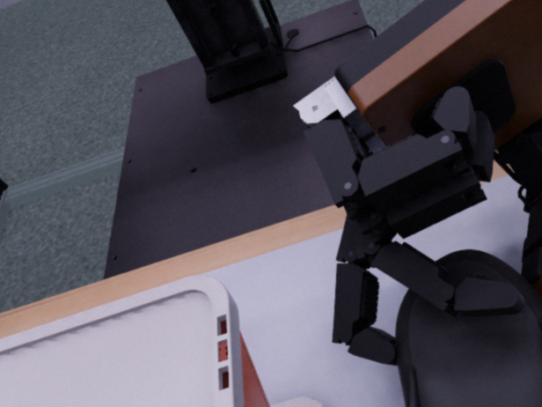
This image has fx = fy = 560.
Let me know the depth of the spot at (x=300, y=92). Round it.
The photo places the spot at (x=300, y=92) at a depth of 106 cm.
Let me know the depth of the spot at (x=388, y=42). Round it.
The photo places the spot at (x=388, y=42) at a depth of 28 cm.
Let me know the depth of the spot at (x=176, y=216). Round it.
The photo places the spot at (x=176, y=216) at a depth of 96 cm.
